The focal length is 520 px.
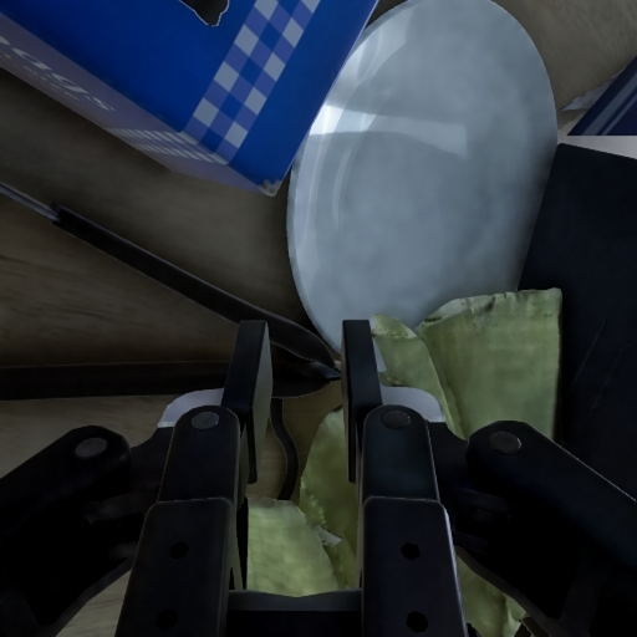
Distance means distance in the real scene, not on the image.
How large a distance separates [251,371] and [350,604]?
0.054 m

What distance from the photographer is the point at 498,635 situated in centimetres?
28.6

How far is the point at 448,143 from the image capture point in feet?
0.833

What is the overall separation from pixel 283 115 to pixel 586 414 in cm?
22.9

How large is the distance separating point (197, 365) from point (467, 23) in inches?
7.23

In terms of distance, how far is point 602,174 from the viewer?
0.249 m

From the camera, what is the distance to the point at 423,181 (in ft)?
0.828

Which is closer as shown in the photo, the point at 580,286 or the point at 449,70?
the point at 449,70

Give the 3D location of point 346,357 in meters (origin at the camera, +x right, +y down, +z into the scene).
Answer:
(0.006, 0.009, 0.117)

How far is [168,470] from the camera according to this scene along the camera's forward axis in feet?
0.276

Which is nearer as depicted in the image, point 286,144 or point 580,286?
point 286,144

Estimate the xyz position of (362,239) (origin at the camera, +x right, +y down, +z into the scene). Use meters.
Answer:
(0.020, -0.037, 0.242)

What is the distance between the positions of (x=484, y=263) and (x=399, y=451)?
22.7 centimetres

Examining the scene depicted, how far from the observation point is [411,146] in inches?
9.49

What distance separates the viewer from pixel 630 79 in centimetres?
31.0

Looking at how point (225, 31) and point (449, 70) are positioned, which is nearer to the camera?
point (225, 31)

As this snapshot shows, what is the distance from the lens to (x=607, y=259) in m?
0.251
